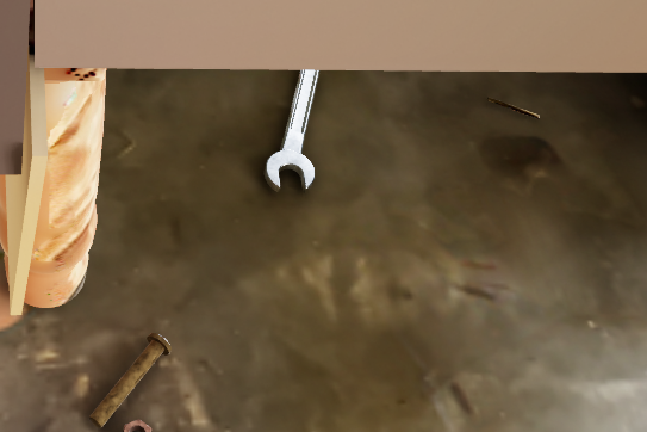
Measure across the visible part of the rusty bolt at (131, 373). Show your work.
True size ≈ 6.5 cm
Edge pixels: (89, 420), (164, 338)
Apparent size = √((164 - 89)² + (420 - 338)²) = 111 px
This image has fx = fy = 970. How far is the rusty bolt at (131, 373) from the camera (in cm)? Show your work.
Distance = focal length × true size / apparent size = 970 × 6.5 / 111 = 56.8 cm
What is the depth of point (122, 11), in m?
0.237
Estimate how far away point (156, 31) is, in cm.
24.5
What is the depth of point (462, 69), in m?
0.274
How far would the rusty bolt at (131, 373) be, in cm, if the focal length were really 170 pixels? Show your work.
Distance = focal length × true size / apparent size = 170 × 6.5 / 111 = 10.0 cm
